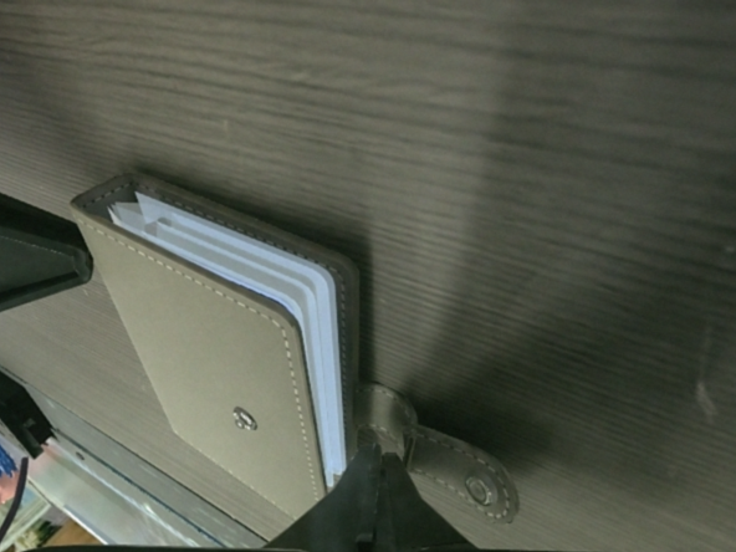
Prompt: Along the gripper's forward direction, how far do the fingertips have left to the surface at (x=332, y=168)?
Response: ~16 millimetres

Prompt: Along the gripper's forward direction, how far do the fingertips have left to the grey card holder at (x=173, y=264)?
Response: ~9 millimetres

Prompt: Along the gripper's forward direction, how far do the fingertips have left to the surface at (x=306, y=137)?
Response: ~18 millimetres

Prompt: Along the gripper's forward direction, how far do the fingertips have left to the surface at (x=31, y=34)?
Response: ~60 millimetres

